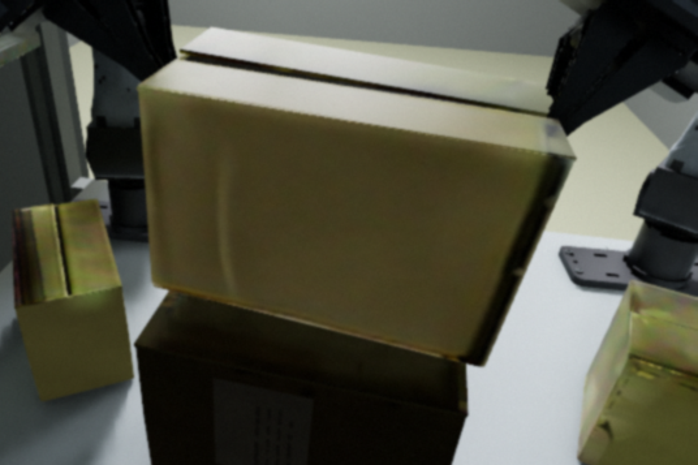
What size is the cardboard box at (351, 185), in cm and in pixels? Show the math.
Actual size ≈ 20.5 cm
Endpoints: (142, 134), (542, 232)
Apparent size = sqrt((542 - 142)^2 + (232 - 134)^2) = 412 px
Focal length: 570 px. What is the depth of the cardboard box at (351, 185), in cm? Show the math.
Distance from the camera = focal length * actual size / apparent size = 570 * 20.5 / 412 = 28.4 cm
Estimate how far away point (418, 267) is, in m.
0.30
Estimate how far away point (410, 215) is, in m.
0.28
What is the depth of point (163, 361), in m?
0.36
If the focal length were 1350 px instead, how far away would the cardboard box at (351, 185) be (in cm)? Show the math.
Distance from the camera = focal length * actual size / apparent size = 1350 * 20.5 / 412 = 67.2 cm
